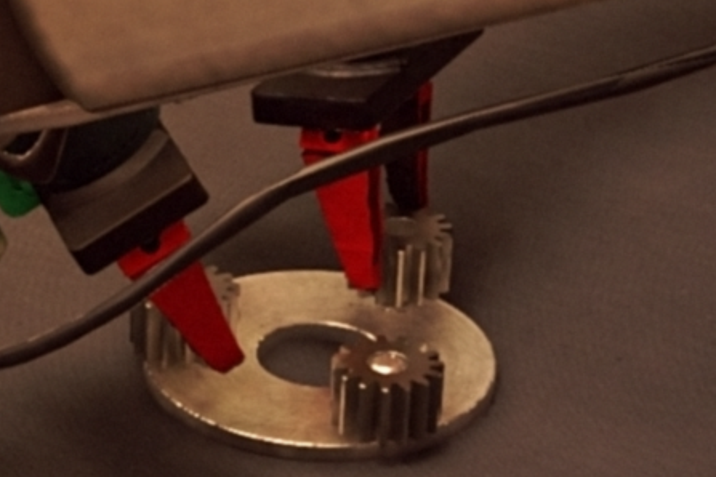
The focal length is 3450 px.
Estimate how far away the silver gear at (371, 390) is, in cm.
130.5
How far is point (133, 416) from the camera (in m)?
1.315
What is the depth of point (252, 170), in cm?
150.3
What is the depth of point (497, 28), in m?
1.655
